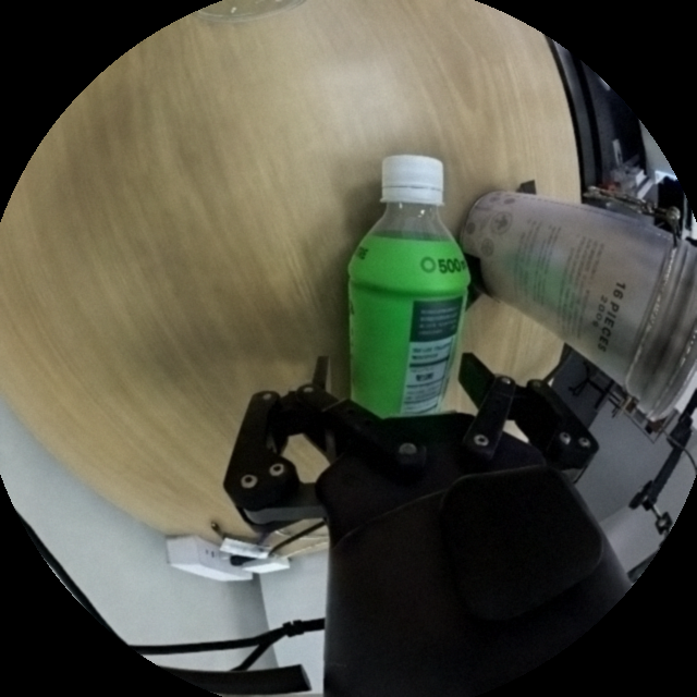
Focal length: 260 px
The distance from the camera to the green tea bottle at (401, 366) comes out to 4.9 inches.
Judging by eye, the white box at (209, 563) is 11.1 inches from the camera.
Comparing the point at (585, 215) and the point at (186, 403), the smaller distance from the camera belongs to the point at (585, 215).
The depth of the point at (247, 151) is 4.1 inches.
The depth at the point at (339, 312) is 6.7 inches.
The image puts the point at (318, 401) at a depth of 4.2 inches.
